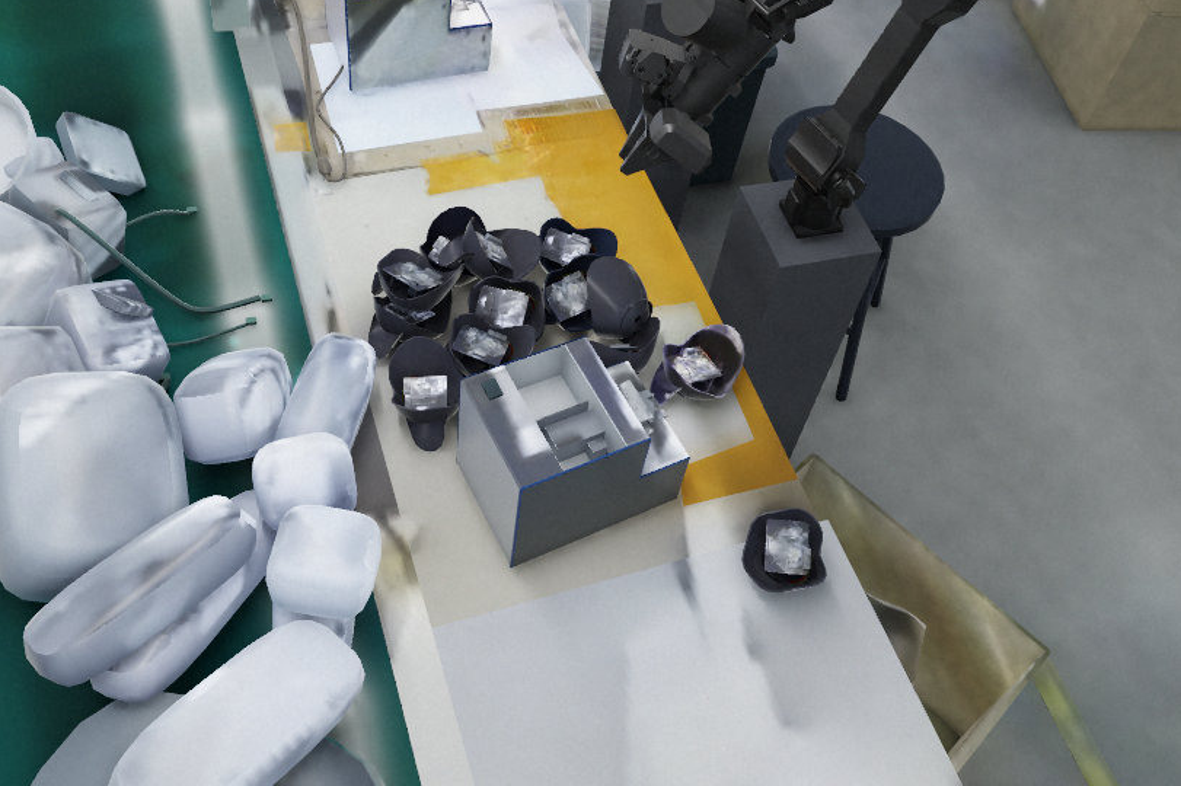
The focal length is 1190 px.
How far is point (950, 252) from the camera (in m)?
2.591
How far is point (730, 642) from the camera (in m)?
1.125
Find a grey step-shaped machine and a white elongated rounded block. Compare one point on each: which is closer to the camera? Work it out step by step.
Grey step-shaped machine: pixel (526, 463), depth ~ 104.2 cm
White elongated rounded block: pixel (290, 687), depth ~ 93.3 cm
Depths: 93.3 < 104.2
Closer: white elongated rounded block
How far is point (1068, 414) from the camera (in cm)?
235.1
